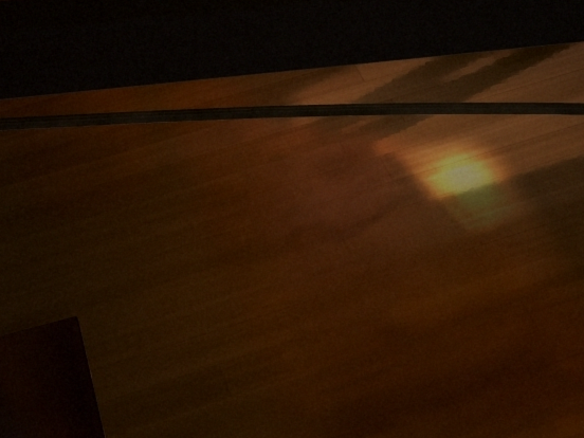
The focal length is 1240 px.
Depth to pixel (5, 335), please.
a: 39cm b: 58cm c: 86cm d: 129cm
d: 129cm
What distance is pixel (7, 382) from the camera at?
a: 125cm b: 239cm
a: 125cm
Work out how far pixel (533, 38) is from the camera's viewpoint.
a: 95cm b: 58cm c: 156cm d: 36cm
d: 36cm
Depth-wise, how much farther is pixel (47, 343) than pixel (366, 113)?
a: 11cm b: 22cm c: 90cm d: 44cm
c: 90cm
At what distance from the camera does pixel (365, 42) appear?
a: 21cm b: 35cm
b: 35cm
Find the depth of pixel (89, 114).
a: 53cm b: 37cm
b: 37cm
